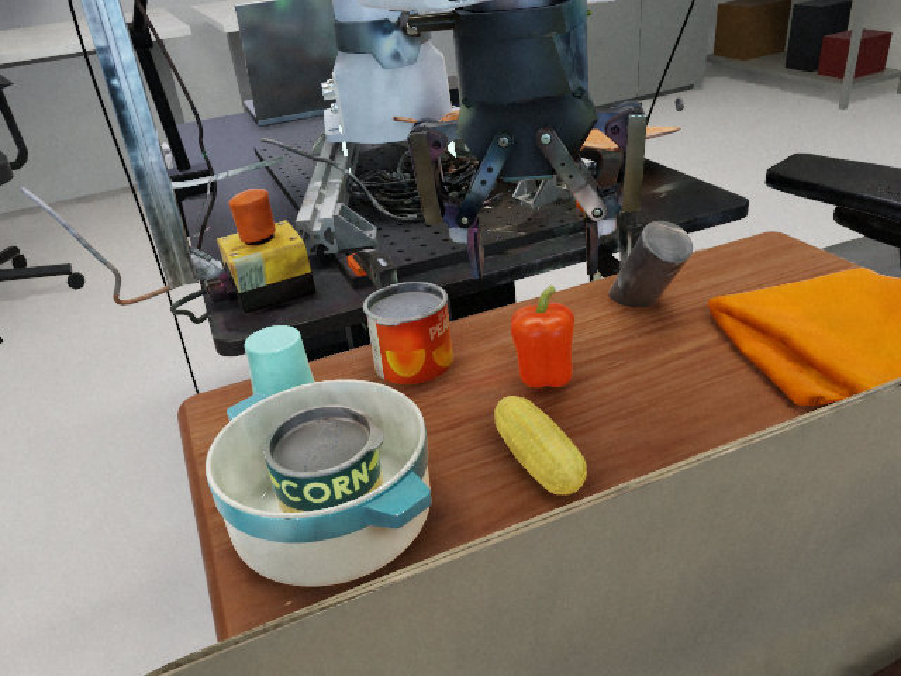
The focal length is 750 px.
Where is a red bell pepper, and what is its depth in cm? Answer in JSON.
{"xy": [542, 338], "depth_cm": 52.5}
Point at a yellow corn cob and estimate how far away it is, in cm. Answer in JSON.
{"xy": [553, 465], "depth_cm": 44.0}
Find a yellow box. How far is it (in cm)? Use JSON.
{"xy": [266, 268], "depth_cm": 70.7}
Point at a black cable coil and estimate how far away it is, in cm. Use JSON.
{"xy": [400, 185], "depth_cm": 85.0}
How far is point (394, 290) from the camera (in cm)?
60.1
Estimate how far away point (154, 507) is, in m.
1.594
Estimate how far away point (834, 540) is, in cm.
33.0
